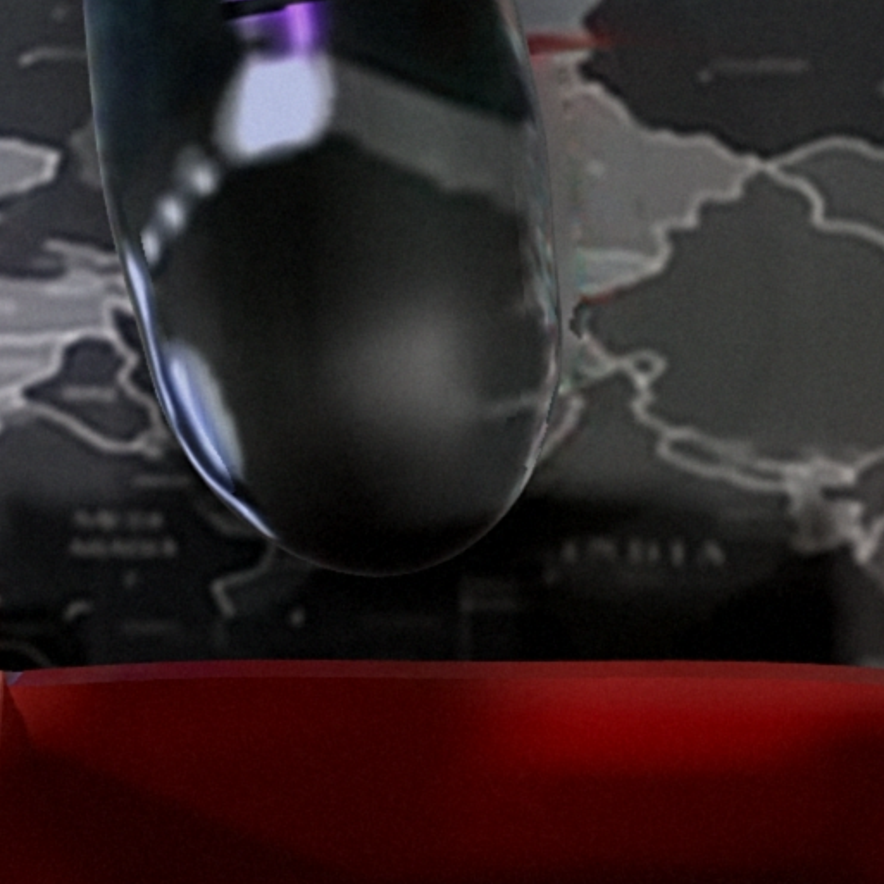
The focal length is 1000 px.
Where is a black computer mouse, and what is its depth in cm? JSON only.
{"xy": [395, 383], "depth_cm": 12.8}
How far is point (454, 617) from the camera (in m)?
0.16
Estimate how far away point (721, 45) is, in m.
0.17
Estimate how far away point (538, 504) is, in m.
0.16
